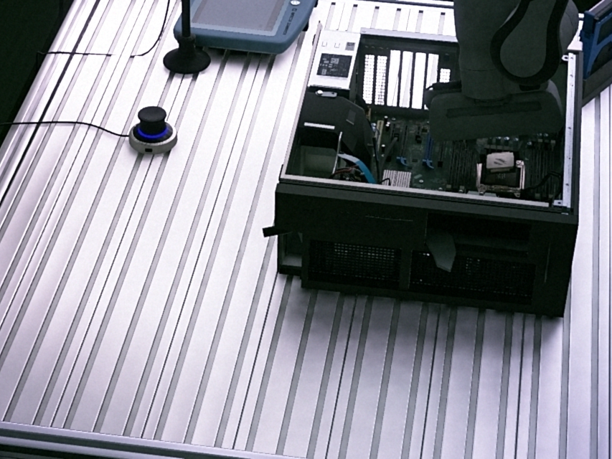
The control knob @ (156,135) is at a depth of 8 feet.
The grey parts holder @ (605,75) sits 9 feet from the camera.
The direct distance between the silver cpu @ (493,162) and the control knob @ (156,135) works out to 2 feet.
